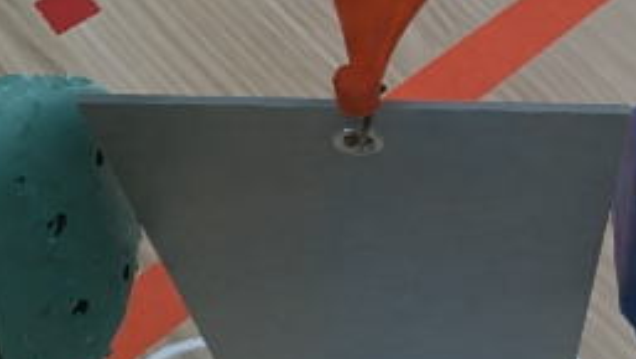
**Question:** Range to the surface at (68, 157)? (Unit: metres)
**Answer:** 0.11

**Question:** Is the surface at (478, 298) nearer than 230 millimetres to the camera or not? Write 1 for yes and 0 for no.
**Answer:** 1

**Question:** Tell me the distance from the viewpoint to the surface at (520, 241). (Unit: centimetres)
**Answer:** 11

